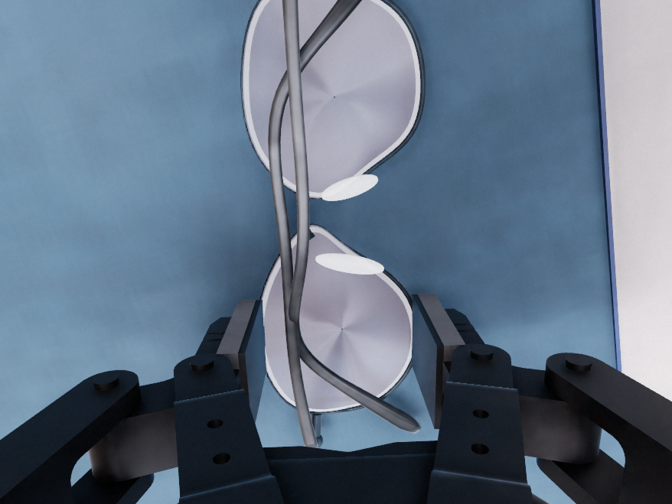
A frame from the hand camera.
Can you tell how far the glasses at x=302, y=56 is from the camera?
Estimated at 124 millimetres.

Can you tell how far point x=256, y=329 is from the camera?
Estimated at 139 millimetres.

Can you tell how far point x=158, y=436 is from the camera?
Estimated at 106 millimetres.

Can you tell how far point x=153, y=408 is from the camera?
Estimated at 106 millimetres.

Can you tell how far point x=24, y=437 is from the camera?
Estimated at 89 millimetres.

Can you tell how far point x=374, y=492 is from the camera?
Estimated at 75 millimetres.

